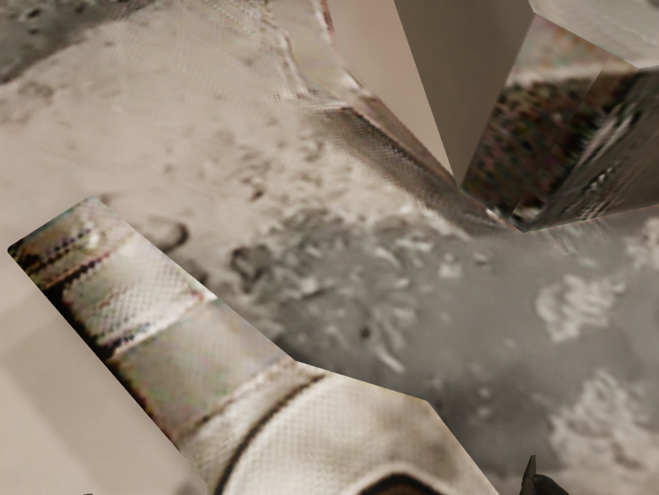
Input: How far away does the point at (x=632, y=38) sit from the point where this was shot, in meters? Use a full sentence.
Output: The depth of the point at (x=632, y=38) is 0.108 m.
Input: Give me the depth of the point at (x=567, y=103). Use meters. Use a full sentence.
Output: The point at (x=567, y=103) has a depth from the camera of 0.120 m.
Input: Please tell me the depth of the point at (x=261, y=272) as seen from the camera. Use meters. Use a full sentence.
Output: The range from the camera to the point at (x=261, y=272) is 0.153 m.
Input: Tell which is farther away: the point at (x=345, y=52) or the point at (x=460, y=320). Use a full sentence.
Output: For the point at (x=345, y=52) versus the point at (x=460, y=320), the deeper object is the point at (x=345, y=52).
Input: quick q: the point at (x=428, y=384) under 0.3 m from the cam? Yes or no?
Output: Yes
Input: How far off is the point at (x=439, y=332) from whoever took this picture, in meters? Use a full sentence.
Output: In this image, the depth of the point at (x=439, y=332) is roughly 0.146 m.
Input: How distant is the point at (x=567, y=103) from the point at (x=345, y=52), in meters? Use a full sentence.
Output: distance from the point at (x=345, y=52) to the point at (x=567, y=103) is roughly 0.095 m
